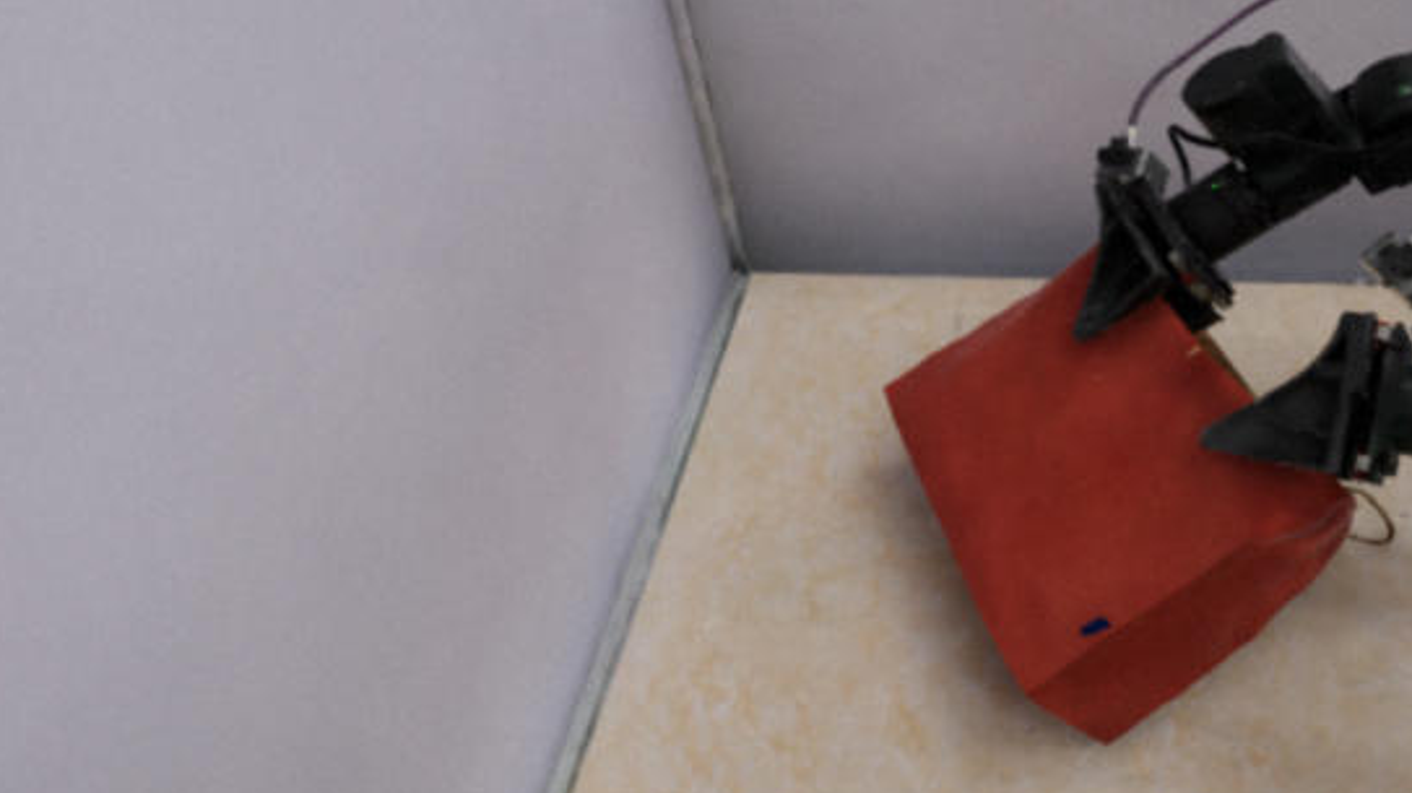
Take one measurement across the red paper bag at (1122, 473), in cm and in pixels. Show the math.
True size ≈ 24.7 cm
Edge pixels: (970, 587), (1245, 383)
Apparent size = √((1245 - 970)² + (587 - 383)²) = 342 px
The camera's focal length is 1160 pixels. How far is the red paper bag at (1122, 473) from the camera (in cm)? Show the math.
Depth = focal length × true size / apparent size = 1160 × 24.7 / 342 = 83.8 cm
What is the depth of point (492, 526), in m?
0.922
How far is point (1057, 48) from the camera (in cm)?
116.7
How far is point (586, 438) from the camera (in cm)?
108.3
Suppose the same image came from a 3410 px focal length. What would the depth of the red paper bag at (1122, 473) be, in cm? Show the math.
Depth = focal length × true size / apparent size = 3410 × 24.7 / 342 = 246.3 cm
